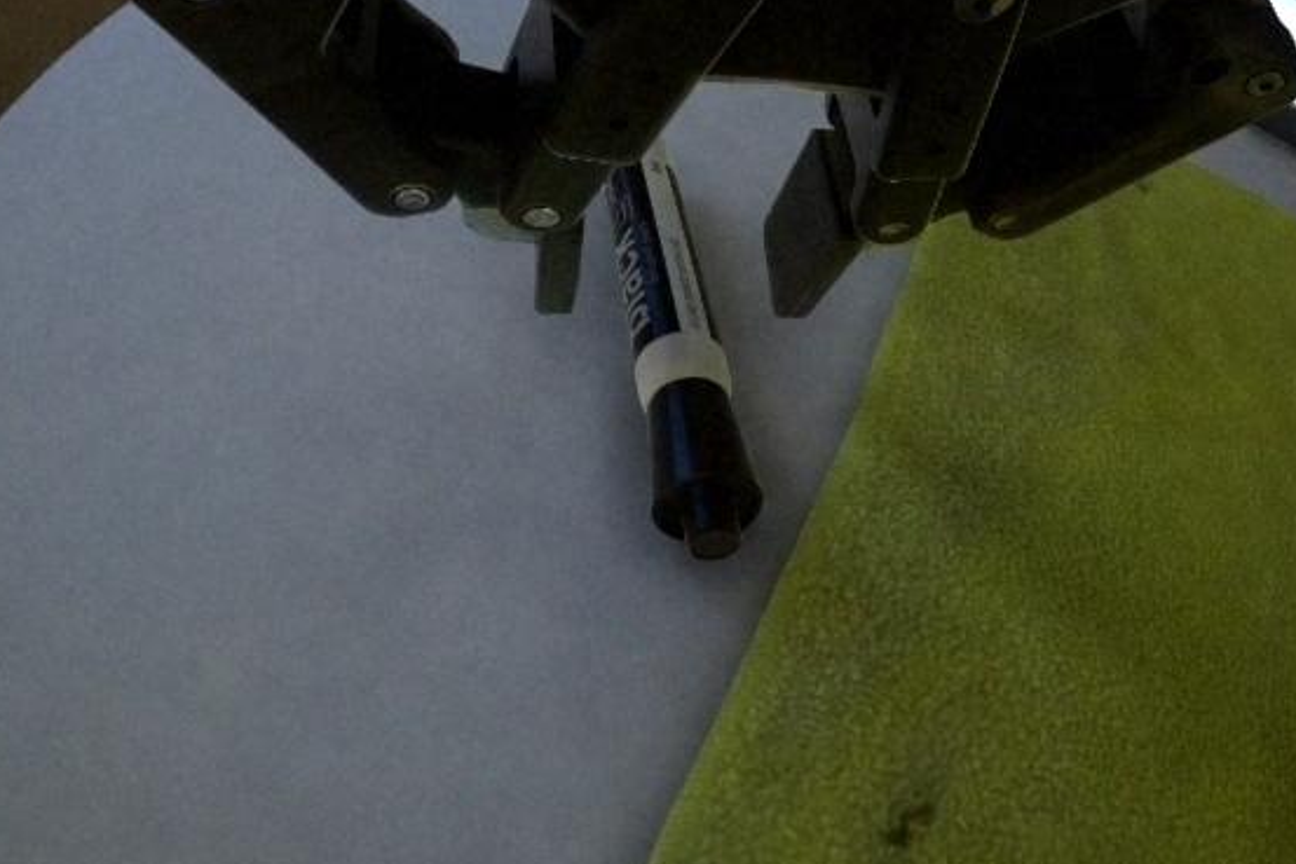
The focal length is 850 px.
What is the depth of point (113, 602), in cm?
13.0
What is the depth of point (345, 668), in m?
0.125
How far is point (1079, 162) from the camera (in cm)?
9.3
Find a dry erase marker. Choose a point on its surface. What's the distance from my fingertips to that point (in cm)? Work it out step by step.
Where the fingertips would meet: pixel (670, 275), depth: about 16.1 cm
Dry erase marker: pixel (638, 218), depth: about 17.1 cm
Forward = object depth - fingertip depth = 17.1 - 16.1 = 1.0 cm
Right of the fingertips: about -0.5 cm
Down from the fingertips: about -1.5 cm
Total distance = sqrt(forward^2 + right^2 + down^2) = sqrt(1.0^2 + (-0.5)^2 + (-1.5)^2) = 1.9 cm
